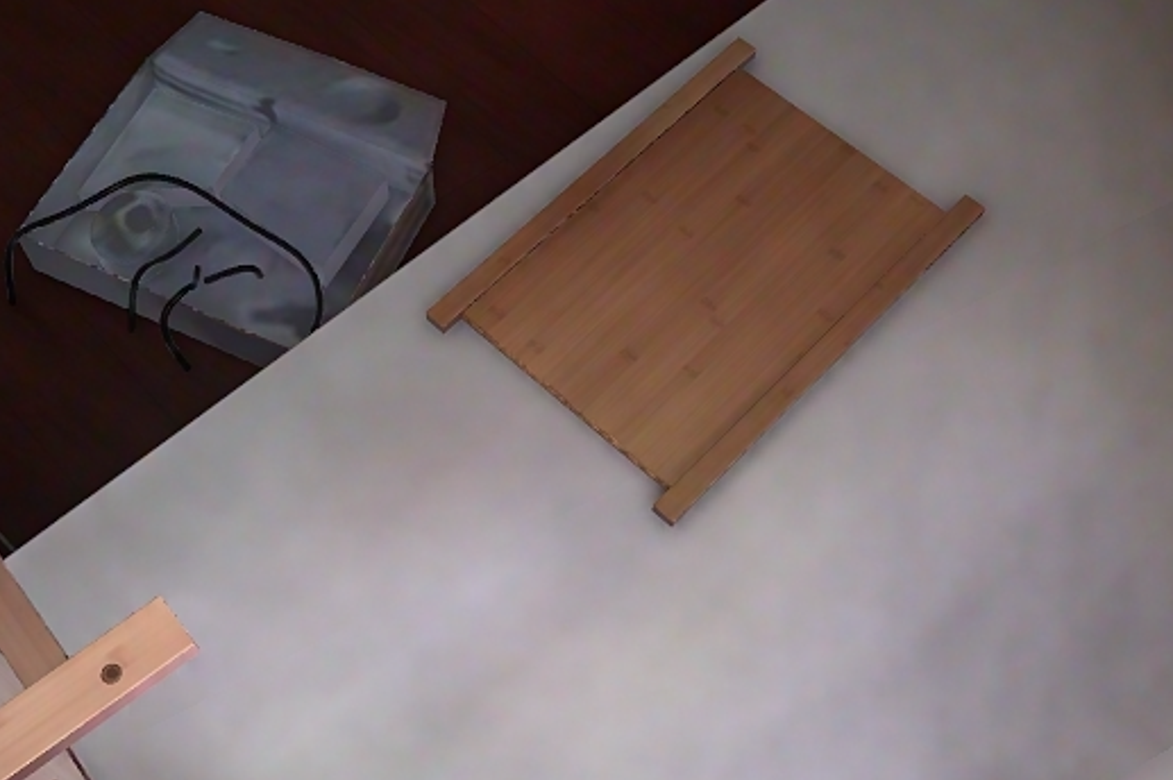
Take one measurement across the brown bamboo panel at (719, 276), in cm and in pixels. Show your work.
Actual size: about 22.6 cm
Opposite edges: (601, 158), (821, 378)
Size in pixels = sqrt((821 - 601)^2 + (378 - 158)^2) = 311 px
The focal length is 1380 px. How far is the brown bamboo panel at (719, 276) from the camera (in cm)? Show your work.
Depth = focal length * actual size / size in pixels = 1380 * 22.6 / 311 = 100.3 cm
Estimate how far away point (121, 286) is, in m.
1.460
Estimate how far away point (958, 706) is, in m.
0.833
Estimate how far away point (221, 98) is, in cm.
156.3
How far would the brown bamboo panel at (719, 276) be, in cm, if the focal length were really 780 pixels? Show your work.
Depth = focal length * actual size / size in pixels = 780 * 22.6 / 311 = 56.7 cm
